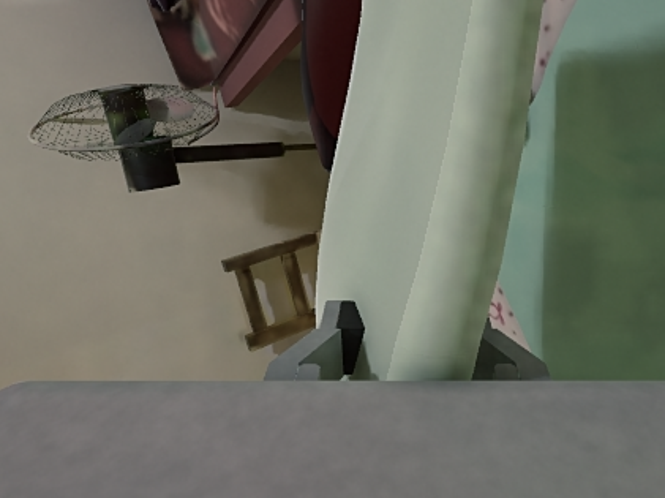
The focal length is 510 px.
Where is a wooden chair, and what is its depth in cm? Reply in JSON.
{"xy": [296, 283], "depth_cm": 169.6}
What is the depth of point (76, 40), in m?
1.466
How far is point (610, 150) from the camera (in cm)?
32.8
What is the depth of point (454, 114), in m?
0.107
